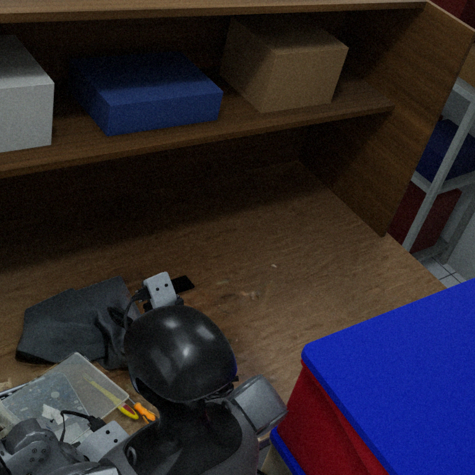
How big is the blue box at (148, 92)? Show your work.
True size ≈ 29.3 cm
Endpoints: (75, 98), (219, 88)
Size in the image = √((219 − 75)² + (98 − 88)²) = 144 px
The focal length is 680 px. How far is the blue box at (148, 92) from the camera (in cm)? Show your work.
Distance = focal length × true size ÷ size in the image = 680 × 29.3 ÷ 144 = 138.4 cm
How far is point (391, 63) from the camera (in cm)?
176.2
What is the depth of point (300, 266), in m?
1.749
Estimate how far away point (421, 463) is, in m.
0.945
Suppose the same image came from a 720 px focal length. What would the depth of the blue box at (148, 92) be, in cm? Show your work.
Distance = focal length × true size ÷ size in the image = 720 × 29.3 ÷ 144 = 146.5 cm
